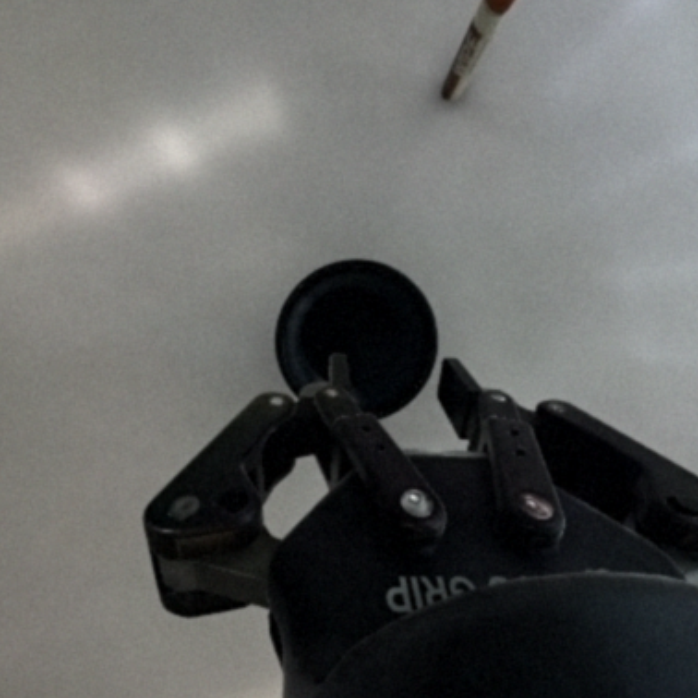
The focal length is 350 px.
| sensor-to-marker at pixel (488, 24) distance | 0.231 m |
| Distance (the marker at pixel (488, 24), the spot at pixel (45, 61)) | 0.337 m |
| the spot at pixel (541, 76) observed depth | 0.313 m |
| the spot at pixel (571, 346) distance from lens | 0.332 m |
| the spot at pixel (24, 355) depth estimate | 0.311 m |
| distance from camera to the spot at pixel (93, 606) | 0.331 m |
| depth of the spot at pixel (45, 61) | 0.295 m |
| the spot at pixel (529, 283) camera distance | 0.326 m |
